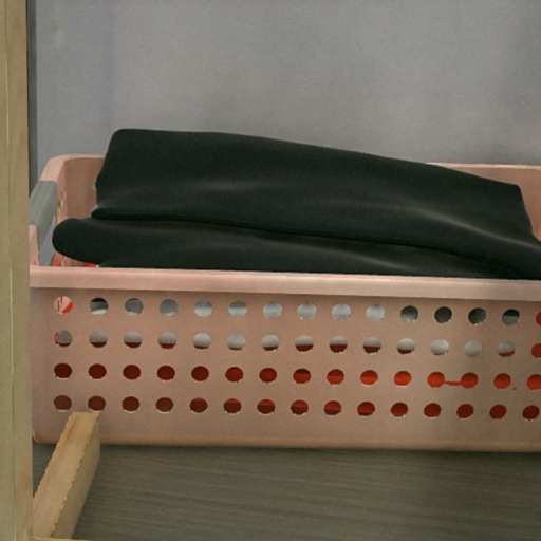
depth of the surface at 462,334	55.7 cm
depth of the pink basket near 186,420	56.6 cm
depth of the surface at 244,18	74.9 cm
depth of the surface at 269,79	75.8 cm
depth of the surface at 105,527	50.6 cm
